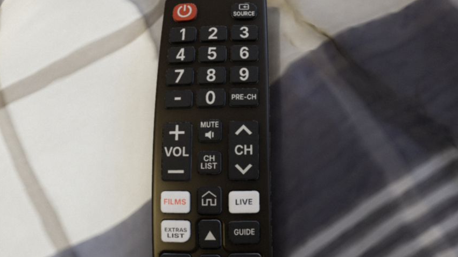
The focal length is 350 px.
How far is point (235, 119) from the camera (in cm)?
12.2
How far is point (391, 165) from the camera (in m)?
0.116
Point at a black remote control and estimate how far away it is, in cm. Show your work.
Pixel: (222, 111)
Opposite edges: (151, 187), (270, 185)
Span in pixels = sqrt((270 - 151)**2 + (187 - 185)**2) = 119 px
Real span ~ 4.1 cm
Depth = focal length * real span / span in pixels = 350 * 4.1 / 119 = 12.1 cm
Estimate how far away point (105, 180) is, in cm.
14.6
